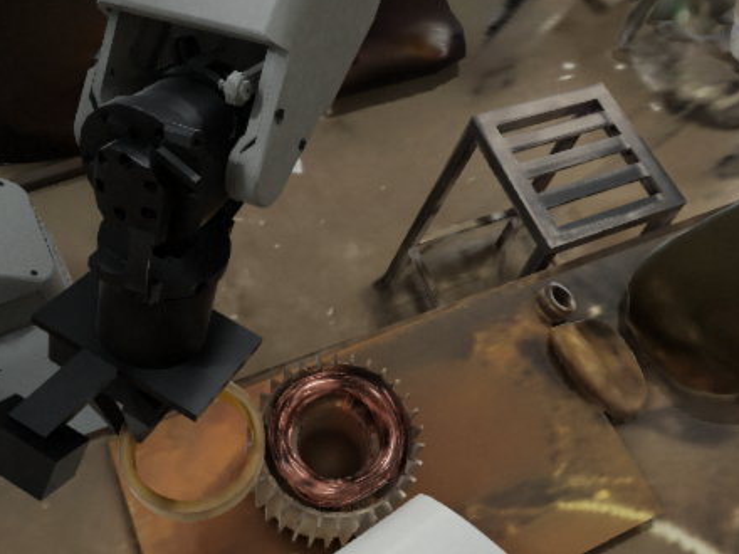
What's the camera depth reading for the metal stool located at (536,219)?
About 1046 millimeters from the camera.

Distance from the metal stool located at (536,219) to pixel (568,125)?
My estimate is 197 millimeters.

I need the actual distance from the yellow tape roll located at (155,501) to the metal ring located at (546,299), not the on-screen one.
Around 410 millimeters, point to point.

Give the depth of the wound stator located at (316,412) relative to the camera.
551 millimeters.

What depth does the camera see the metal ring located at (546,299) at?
Estimated at 687 millimeters.

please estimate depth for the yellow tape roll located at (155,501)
420 millimeters, roughly.

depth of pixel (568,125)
Close to 1142 millimeters.

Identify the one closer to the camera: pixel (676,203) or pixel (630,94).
Pixel (676,203) is nearer the lens.

